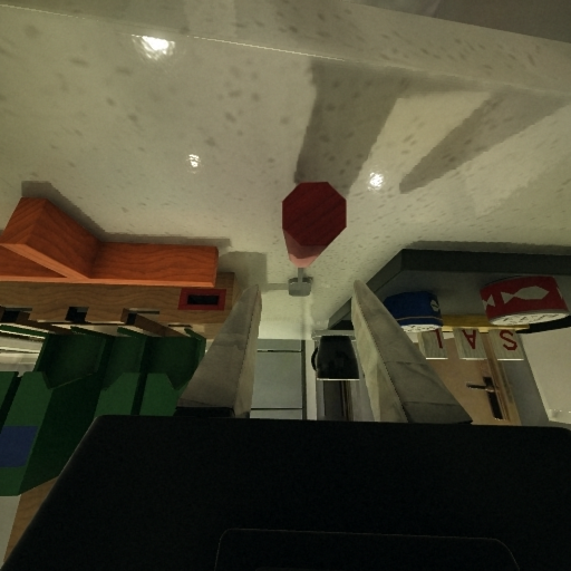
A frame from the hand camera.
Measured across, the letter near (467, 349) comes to 4 cm.
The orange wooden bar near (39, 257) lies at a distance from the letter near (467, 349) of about 47 cm.
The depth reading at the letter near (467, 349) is 34 cm.
